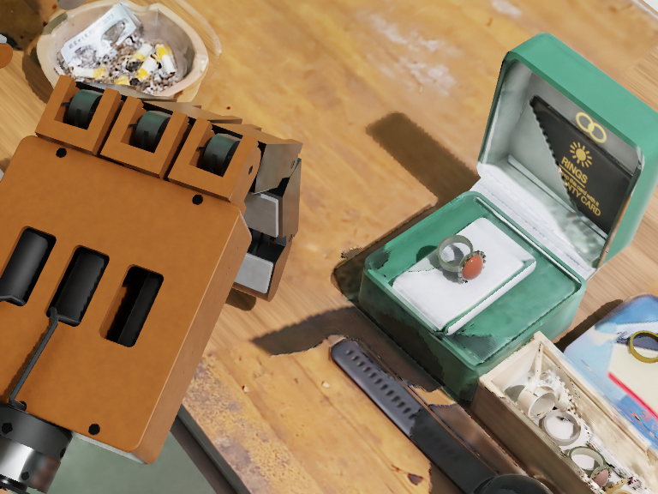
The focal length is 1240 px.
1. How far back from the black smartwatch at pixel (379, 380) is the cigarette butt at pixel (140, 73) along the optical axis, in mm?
120 millimetres
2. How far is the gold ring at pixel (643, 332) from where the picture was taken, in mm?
727 millimetres
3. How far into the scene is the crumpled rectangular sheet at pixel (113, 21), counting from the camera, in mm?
854 millimetres
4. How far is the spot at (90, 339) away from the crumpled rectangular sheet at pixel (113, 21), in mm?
354 millimetres
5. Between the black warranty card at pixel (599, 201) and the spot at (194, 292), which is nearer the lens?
The spot at (194, 292)
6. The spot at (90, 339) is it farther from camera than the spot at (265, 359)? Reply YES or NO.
NO
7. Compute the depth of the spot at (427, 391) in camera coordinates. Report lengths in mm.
719 millimetres
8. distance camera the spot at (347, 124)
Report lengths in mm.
851 millimetres
